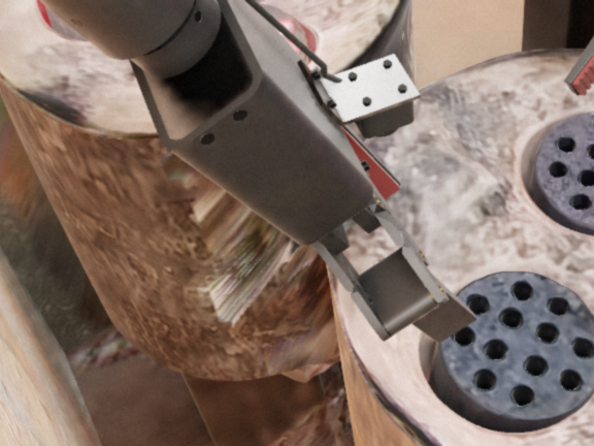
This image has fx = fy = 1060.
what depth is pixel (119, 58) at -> approximately 36.6 cm
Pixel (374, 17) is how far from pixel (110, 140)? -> approximately 22.3 cm
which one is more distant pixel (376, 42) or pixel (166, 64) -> pixel (376, 42)
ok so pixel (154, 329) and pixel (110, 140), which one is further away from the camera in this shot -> pixel (154, 329)
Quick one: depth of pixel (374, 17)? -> approximately 81.5 cm
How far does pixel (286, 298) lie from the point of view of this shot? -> approximately 97.8 cm
